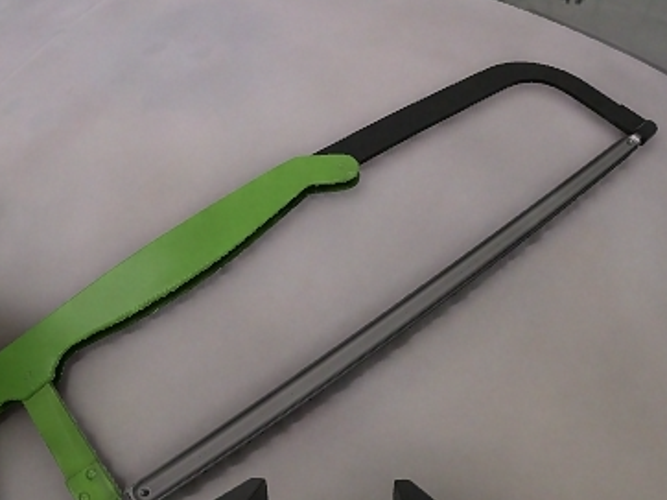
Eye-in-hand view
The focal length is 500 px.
Relative to the camera, the spot at (223, 41) sits at a depth of 0.311 metres.
Relative to the camera, the dark grey saw blade located at (210, 451) sits at a depth of 0.164 metres.
The distance of the spot at (387, 329) from the dark grey saw blade located at (210, 451) is about 0.081 metres.
Between the spot at (382, 401) and the spot at (303, 28), the more distant from the lens is the spot at (303, 28).
Comparing the spot at (616, 242) with the spot at (387, 329), the nearer to the camera is the spot at (387, 329).
The z-distance from the camera to the spot at (345, 392) is 0.188 metres.
distance from the spot at (358, 478) to the spot at (223, 41) is roughly 0.278 metres
